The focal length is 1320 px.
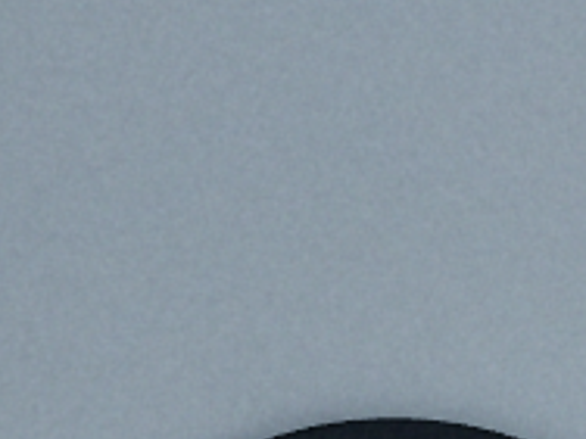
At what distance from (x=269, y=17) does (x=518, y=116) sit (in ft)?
0.278

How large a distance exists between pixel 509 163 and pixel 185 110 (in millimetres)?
101

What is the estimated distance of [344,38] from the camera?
0.426 meters

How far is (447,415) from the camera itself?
14.80 inches

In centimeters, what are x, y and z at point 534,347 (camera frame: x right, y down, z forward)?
(7.0, 3.7, 38.7)

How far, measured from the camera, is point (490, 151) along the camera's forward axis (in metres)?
0.413

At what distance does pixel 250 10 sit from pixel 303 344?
4.49 inches

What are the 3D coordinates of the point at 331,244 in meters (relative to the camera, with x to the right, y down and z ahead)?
(0.012, 0.008, 0.396)

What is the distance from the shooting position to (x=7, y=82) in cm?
41.1

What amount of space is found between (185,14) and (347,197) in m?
0.081

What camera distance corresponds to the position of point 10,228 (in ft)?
1.279

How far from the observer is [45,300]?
1.251 feet

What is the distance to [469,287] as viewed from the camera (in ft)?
1.290

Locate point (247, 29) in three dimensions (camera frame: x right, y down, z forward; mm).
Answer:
(-15, -60, 425)

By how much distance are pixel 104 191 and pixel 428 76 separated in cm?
10.9

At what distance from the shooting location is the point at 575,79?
16.79 inches

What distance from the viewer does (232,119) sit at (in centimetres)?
41.1
